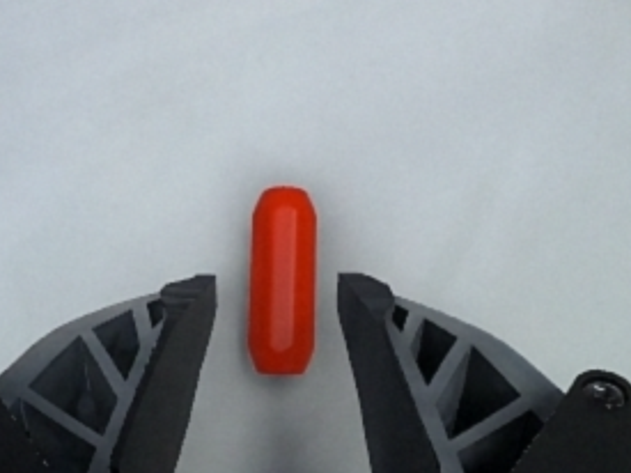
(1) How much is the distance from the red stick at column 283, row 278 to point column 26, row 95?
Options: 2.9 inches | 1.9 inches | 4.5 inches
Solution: 4.5 inches
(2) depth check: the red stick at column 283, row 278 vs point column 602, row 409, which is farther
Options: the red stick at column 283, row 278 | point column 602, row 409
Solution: the red stick at column 283, row 278
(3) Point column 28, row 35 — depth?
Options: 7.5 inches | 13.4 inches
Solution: 7.5 inches
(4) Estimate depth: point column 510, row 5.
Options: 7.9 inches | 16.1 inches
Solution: 7.9 inches
